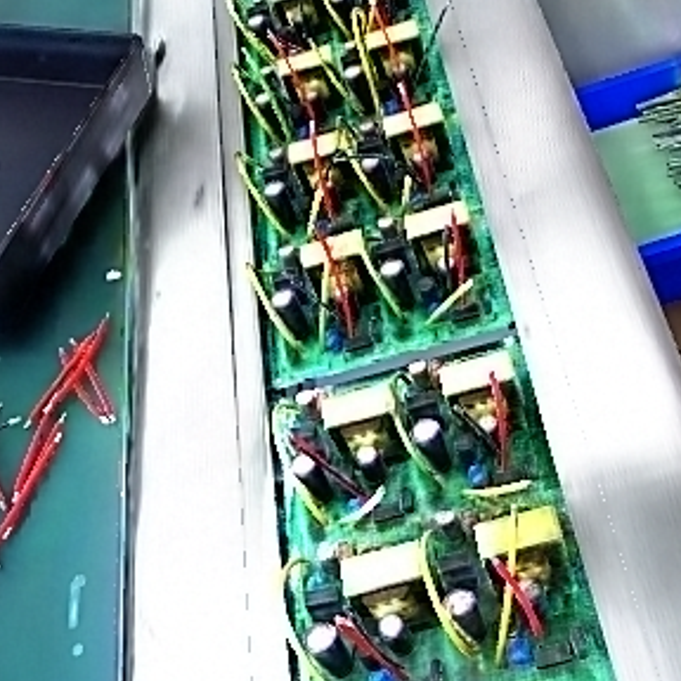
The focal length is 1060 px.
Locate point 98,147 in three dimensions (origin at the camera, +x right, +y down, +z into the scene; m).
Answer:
(-0.101, -0.079, 0.485)

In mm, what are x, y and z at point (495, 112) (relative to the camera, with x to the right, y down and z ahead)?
(67, -96, 466)

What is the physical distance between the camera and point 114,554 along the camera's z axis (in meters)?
0.348

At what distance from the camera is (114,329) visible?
16.73 inches

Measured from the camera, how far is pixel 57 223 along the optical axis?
1.495 ft

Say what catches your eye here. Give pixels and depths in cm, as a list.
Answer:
- conveyor rail (656,568): 29.6 cm

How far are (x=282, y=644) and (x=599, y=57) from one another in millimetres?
1048

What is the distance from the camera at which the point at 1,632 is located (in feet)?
1.117

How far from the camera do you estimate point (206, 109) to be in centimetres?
52.8

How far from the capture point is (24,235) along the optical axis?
1.416 ft

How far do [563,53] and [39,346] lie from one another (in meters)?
0.930

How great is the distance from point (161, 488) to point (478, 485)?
0.112 m

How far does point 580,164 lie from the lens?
427mm

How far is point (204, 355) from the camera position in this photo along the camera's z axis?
414 millimetres
